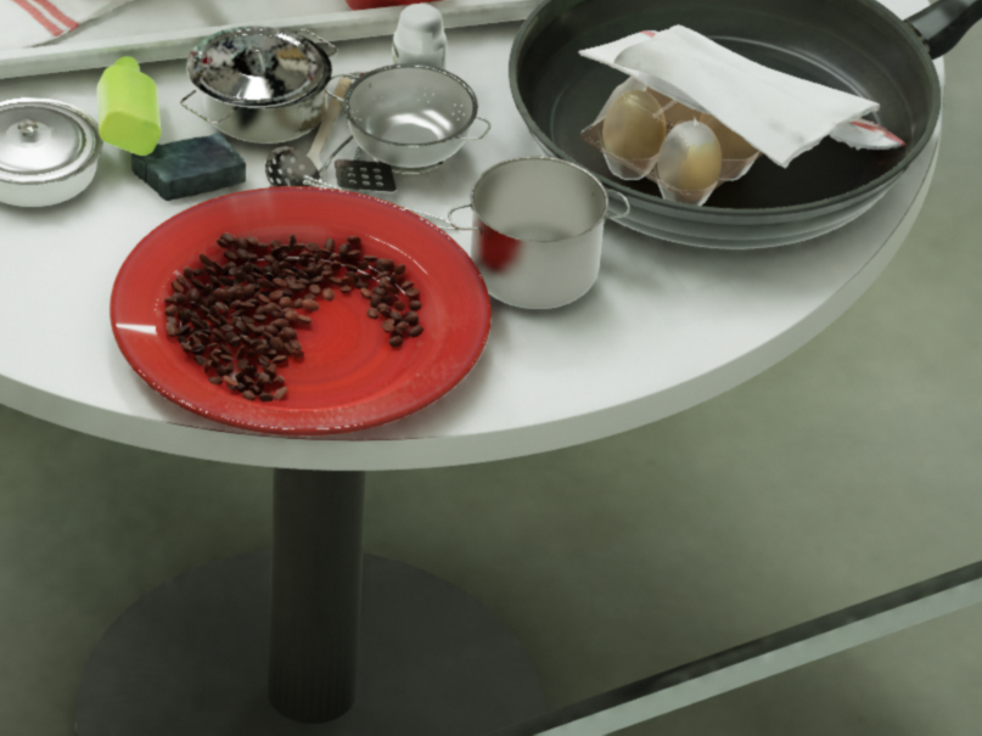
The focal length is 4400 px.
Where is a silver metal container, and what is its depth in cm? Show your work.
Location: (529, 267)
Edges: (472, 186), (597, 272)
Size in pixels = √((597 − 472)² + (272 − 186)²) = 152 px
True size ≈ 10.5 cm
Depth = focal length × true size ÷ size in pixels = 4400 × 10.5 ÷ 152 = 303.9 cm
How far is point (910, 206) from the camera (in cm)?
314.2
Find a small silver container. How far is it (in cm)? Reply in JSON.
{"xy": [417, 131], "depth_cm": 317.1}
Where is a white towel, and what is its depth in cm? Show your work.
Location: (783, 107)
Edges: (602, 45), (866, 149)
Size in pixels = √((866 − 602)² + (149 − 45)²) = 284 px
True size ≈ 20.1 cm
Depth = focal length × true size ÷ size in pixels = 4400 × 20.1 ÷ 284 = 311.4 cm
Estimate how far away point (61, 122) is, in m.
3.122
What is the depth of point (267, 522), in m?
3.921
